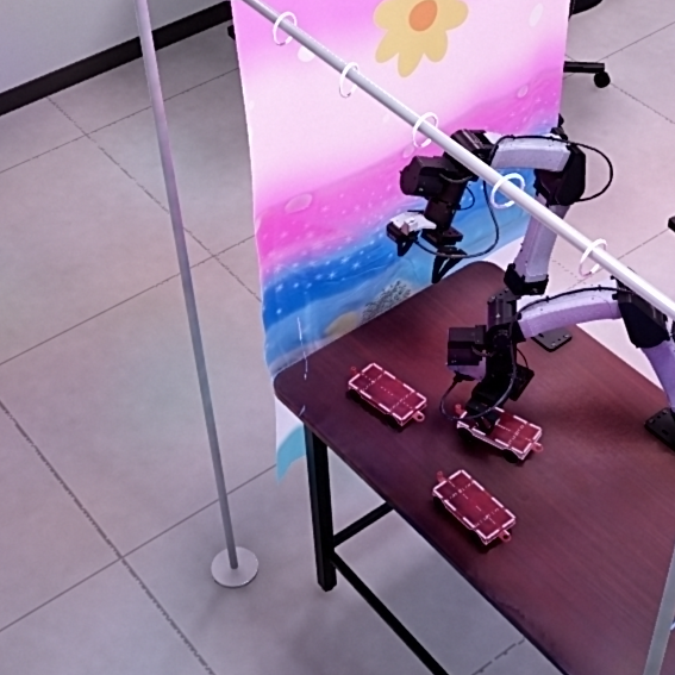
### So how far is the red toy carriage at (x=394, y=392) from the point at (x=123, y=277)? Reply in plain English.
The straight-line distance between the red toy carriage at (x=394, y=392) and the point at (x=123, y=277) is 1.64 m.

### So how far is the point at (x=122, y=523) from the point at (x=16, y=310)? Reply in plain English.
The straight-line distance between the point at (x=122, y=523) and the point at (x=16, y=310) is 0.89 m.

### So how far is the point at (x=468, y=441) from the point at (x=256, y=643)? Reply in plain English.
The straight-line distance between the point at (x=468, y=441) and the point at (x=256, y=643) is 0.89 m.

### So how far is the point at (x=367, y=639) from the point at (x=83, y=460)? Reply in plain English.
The straight-line distance between the point at (x=367, y=639) and the point at (x=83, y=460) is 0.94 m.

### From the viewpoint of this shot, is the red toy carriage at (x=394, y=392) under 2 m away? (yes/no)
No

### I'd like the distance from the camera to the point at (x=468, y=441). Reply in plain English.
The point at (x=468, y=441) lies at roughly 2.58 m from the camera.

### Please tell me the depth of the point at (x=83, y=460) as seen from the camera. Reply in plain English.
The scene depth at the point at (x=83, y=460) is 3.55 m.

